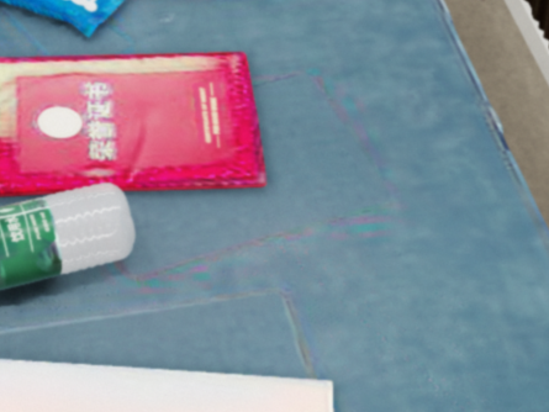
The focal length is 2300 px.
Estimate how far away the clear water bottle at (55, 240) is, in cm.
183.4
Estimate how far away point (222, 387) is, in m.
1.757
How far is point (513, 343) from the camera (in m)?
1.845
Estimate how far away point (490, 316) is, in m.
1.862
